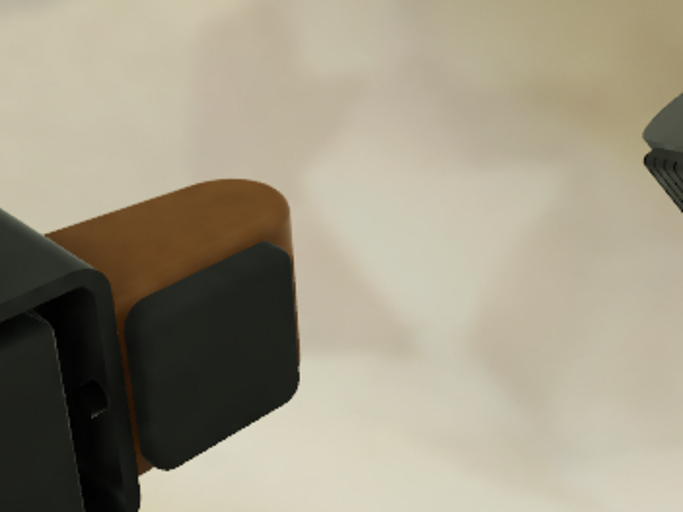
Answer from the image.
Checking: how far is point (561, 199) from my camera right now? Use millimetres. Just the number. 1327
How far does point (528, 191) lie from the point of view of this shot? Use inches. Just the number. 51.9
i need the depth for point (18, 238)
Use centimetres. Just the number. 14.5
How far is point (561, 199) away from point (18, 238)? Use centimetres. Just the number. 121.1
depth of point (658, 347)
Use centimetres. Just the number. 145.3
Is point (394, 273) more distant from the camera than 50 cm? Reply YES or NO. YES
